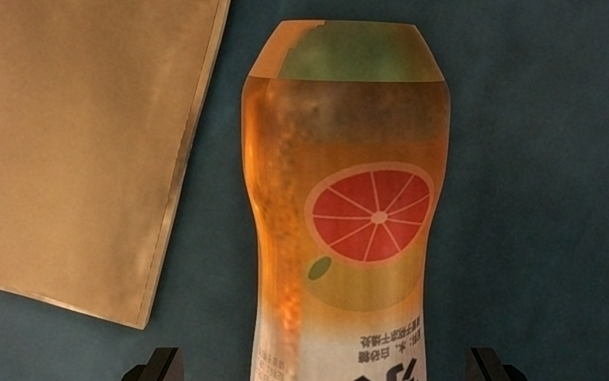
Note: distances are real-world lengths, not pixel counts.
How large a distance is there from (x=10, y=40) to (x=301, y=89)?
0.394 ft

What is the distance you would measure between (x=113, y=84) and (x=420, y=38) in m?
0.11

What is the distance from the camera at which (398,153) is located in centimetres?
16.2

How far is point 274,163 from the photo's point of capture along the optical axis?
16.8 centimetres

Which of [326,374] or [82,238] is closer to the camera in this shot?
[326,374]

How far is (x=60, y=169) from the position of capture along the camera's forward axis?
22.2 cm

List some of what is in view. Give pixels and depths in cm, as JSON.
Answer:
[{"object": "orange drink bottle", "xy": [317, 192], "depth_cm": 16.5}]

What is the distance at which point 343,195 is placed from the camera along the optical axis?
163 millimetres

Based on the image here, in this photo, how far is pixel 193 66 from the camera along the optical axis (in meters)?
0.21

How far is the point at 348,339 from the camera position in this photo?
0.587 feet

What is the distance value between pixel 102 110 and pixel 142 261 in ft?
0.20

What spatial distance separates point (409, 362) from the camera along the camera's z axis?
19.0 centimetres

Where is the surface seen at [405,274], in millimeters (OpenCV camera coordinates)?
(32, 26, 180)

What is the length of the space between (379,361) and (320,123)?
0.08 m

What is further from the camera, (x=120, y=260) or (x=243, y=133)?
(x=120, y=260)

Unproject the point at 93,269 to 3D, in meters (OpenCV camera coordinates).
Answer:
(-0.083, 0.031, 0.232)

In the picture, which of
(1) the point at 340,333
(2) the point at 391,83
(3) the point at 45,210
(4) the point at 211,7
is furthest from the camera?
(3) the point at 45,210

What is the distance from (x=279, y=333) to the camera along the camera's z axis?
0.612 feet
